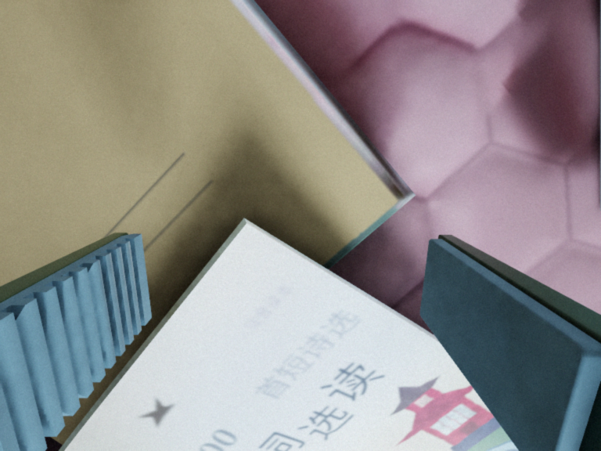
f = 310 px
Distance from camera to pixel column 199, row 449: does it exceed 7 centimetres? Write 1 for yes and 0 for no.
1
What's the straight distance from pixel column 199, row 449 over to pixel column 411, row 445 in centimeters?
11.1
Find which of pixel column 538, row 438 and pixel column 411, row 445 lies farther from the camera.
pixel column 411, row 445
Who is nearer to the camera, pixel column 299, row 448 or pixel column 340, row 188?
pixel column 340, row 188
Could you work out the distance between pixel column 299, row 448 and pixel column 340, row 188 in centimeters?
12.9
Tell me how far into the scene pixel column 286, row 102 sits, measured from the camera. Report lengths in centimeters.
10.9
